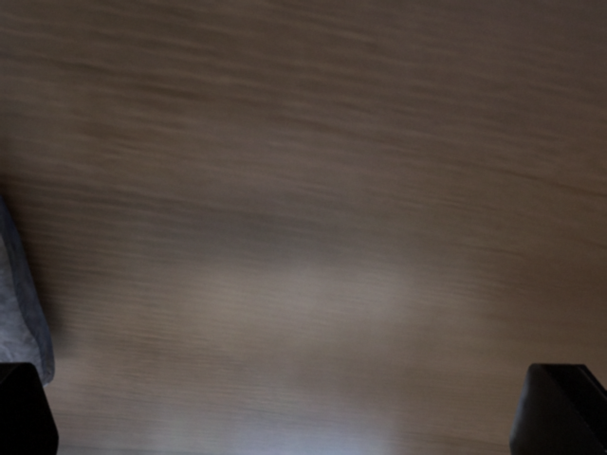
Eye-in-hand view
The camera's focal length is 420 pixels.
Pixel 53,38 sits 0.114 m from the camera.
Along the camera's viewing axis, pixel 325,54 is 0.116 m out.
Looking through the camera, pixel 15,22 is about 0.111 m away.
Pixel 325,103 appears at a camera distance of 0.125 m.
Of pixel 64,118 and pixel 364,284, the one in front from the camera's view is pixel 64,118.
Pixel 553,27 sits 0.113 m from the camera.
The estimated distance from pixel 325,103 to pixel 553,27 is 0.064 m.
